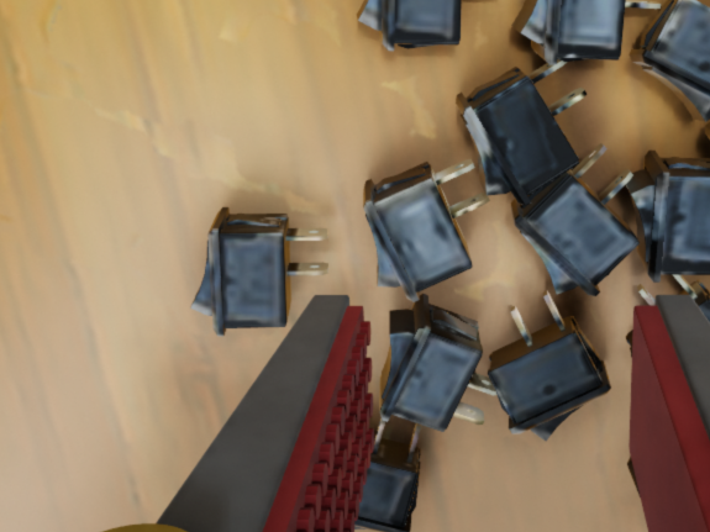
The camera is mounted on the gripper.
Q: Give the end-effector-frame move to the spot at (500, 133), all three parts.
A: 0.0 centimetres left, 2.2 centimetres up and 5.2 centimetres forward, gripper frame.
Q: which direction should the robot hand go, and how much, to face the spot at (414, 35) straight on
A: It needs 1.5 centimetres left and 3.9 centimetres up.
Q: Is the spot at (306, 274) leftward or rightward of the gripper?
A: I'd say left.
Q: The spot at (306, 274): still ahead of the fingertips after they advance 10 centimetres in the direction they face?
A: no
